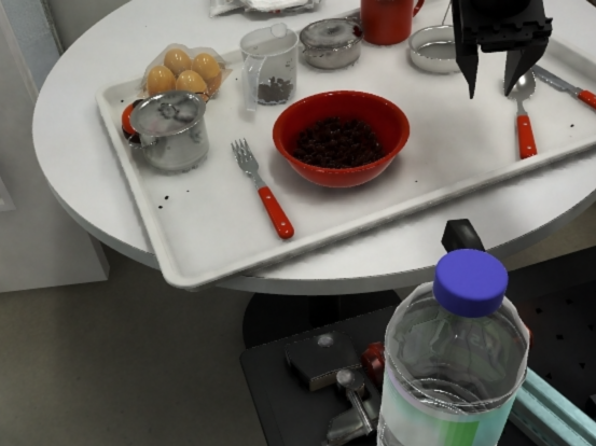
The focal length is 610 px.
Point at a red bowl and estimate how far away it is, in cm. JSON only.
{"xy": [314, 109], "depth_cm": 79.0}
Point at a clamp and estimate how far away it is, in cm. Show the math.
Location: (317, 363)
Edges: (330, 333), (359, 436)
Span in the image = √((359 − 330)² + (436 − 333)²) = 107 px
Physical span ≈ 8.0 cm
Depth = focal length × physical span / span in the image = 610 × 8.0 / 107 = 45.6 cm
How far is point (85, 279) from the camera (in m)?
1.658
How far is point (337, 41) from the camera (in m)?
0.899
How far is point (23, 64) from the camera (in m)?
1.237
